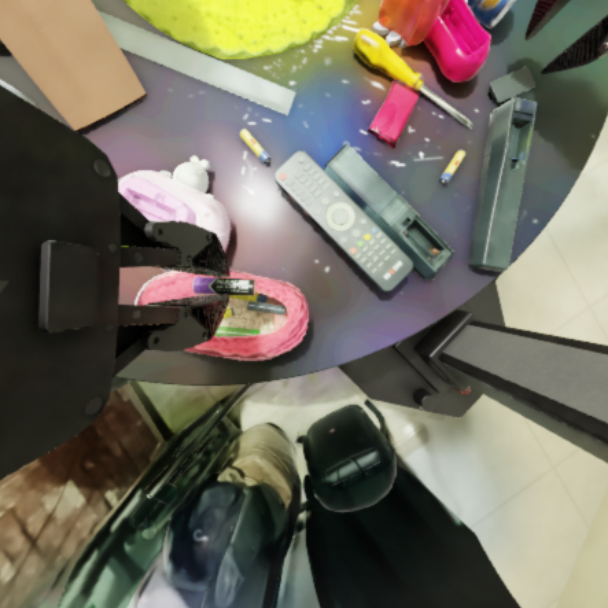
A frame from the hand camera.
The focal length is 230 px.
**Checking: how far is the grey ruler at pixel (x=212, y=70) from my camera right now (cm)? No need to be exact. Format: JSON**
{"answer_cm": 24}

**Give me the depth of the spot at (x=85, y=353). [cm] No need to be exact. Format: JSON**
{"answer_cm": 6}

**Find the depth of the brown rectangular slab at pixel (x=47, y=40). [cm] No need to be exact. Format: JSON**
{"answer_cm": 22}

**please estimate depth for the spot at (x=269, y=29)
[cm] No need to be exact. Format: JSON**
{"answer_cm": 24}

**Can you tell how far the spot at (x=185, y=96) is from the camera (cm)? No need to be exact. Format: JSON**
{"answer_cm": 25}

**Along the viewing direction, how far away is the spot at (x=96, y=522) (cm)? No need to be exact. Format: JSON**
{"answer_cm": 68}

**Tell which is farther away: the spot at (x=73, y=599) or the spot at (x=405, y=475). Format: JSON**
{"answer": "spot at (x=405, y=475)"}

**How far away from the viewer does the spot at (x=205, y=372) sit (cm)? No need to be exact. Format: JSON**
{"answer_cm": 28}

